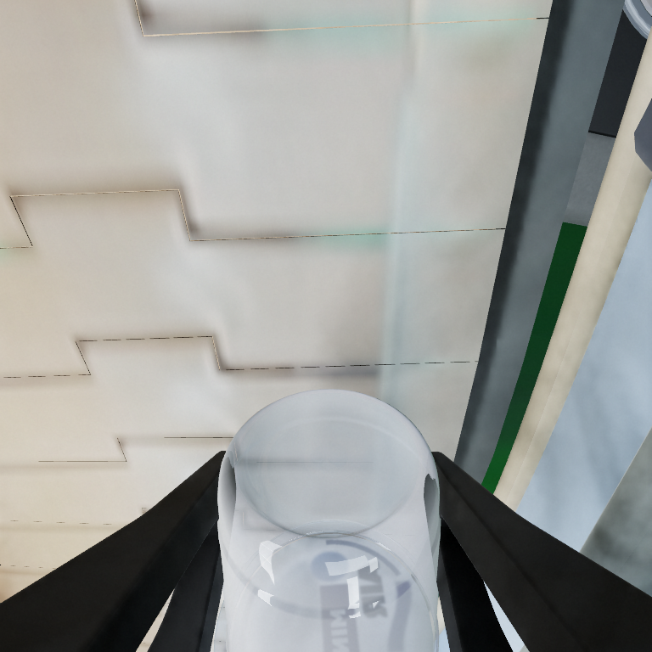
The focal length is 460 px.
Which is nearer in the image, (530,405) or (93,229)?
(93,229)

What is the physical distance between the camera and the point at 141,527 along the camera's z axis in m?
0.072

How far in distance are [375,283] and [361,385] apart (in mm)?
33

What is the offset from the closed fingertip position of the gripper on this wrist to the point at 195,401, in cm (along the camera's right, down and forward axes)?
(-3.8, -1.4, 1.8)

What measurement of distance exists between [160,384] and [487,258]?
0.296 ft

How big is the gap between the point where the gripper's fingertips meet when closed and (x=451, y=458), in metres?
0.052

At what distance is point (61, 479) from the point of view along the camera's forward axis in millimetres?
151

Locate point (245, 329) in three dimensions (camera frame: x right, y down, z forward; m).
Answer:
(-0.020, 0.001, 0.116)

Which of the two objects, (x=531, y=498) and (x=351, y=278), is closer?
(x=351, y=278)

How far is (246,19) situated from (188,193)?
3.3 cm

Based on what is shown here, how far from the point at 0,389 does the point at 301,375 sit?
0.083 metres

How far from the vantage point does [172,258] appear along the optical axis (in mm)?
104

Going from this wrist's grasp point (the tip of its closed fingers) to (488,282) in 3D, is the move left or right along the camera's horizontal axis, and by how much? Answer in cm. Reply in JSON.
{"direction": "right", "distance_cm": 3.7}

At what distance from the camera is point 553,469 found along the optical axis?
132 mm

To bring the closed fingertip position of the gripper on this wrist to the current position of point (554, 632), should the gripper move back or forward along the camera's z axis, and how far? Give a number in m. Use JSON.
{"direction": "back", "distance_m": 0.060}

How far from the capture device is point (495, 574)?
70 mm

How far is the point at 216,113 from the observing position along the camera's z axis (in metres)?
0.086

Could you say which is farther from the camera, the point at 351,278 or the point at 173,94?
the point at 351,278

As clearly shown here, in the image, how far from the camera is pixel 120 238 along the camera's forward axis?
0.101 m

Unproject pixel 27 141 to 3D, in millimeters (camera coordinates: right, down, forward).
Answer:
(-57, -35, 89)

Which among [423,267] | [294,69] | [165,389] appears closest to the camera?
[294,69]

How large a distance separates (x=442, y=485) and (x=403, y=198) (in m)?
0.060

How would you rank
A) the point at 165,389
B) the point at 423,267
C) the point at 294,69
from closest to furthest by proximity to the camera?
1. the point at 294,69
2. the point at 423,267
3. the point at 165,389

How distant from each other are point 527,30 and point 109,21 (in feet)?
0.232

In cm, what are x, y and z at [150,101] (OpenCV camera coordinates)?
(-3.2, -4.1, 8.5)

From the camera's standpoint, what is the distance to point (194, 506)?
0.264 ft

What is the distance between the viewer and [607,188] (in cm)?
9.6
